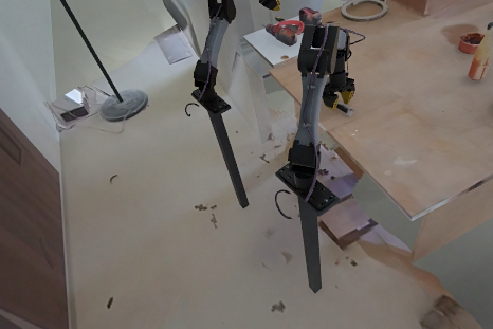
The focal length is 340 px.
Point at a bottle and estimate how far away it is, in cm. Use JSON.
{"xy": [478, 66], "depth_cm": 120.9}
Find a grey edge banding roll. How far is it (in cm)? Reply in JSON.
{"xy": [373, 1], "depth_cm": 179.8}
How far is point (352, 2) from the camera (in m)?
1.82
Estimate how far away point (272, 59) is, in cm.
154.1
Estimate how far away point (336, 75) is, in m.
1.15
